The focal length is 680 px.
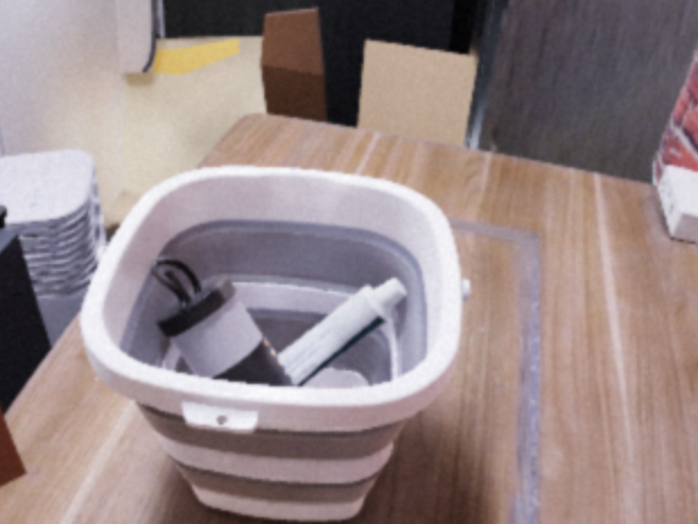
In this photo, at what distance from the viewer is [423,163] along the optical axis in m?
0.964

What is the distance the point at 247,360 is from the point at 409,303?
0.129 m

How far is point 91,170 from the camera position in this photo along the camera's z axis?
1.437 metres

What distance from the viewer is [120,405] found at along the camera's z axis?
586 mm

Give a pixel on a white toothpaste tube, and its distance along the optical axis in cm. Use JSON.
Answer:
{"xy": [326, 342], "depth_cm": 52.0}

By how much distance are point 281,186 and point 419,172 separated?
44.4 centimetres

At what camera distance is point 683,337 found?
2.269 ft

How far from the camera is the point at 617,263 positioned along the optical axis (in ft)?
2.619

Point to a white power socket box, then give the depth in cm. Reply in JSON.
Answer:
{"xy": [685, 213], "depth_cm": 81.8}

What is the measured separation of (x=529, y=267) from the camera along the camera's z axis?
781 mm

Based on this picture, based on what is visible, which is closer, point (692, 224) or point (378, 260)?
point (378, 260)

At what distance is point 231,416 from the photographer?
34.6cm

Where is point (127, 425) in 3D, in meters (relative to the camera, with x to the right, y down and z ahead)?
(-0.198, 0.144, 0.569)

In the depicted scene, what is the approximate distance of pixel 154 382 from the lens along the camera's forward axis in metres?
0.349

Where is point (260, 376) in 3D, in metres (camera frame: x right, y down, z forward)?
(-0.063, 0.080, 0.474)

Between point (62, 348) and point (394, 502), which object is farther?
point (62, 348)

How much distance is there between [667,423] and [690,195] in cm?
40.2

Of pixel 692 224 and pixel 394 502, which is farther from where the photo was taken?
pixel 692 224

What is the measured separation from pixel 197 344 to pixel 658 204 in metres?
0.739
